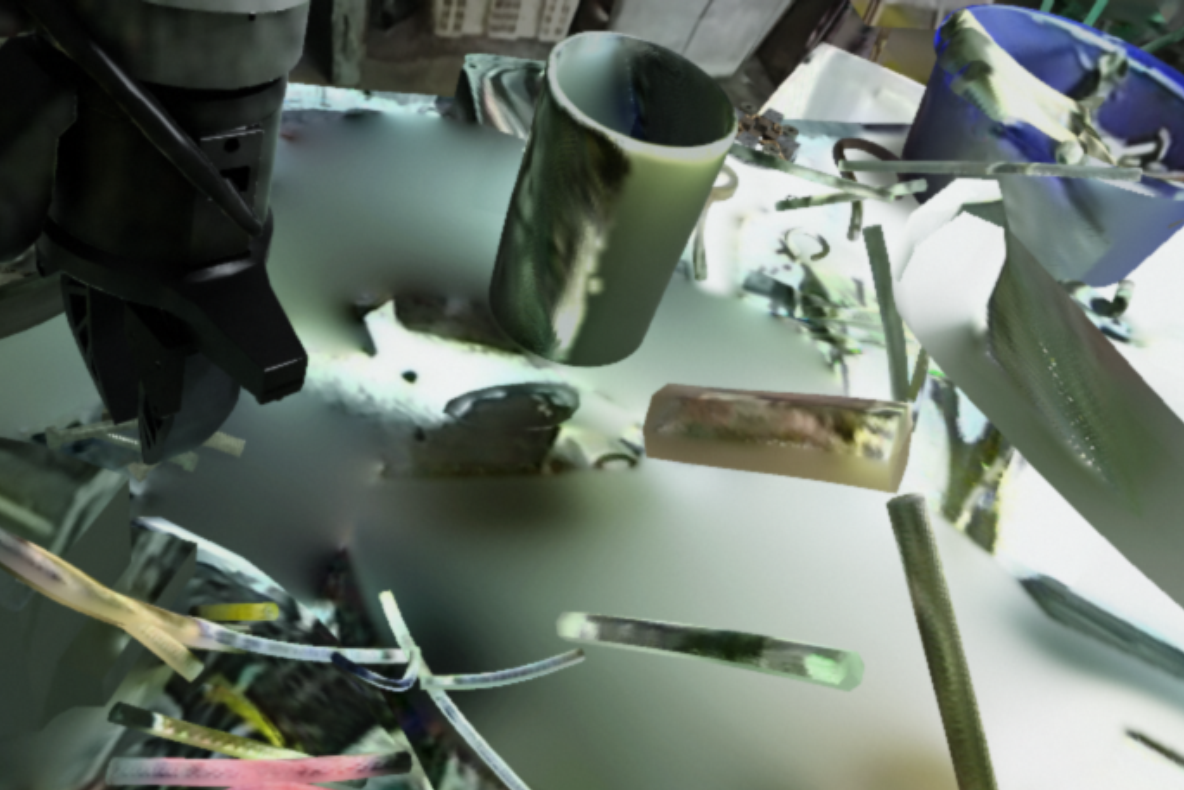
1. For a two-finger grasp, how wide is the hollow metal tube seen at <572, 244>?
Roughly 8.5cm
2. The hollow metal tube seen at <572, 244> — how long is it?
Roughly 15.8cm
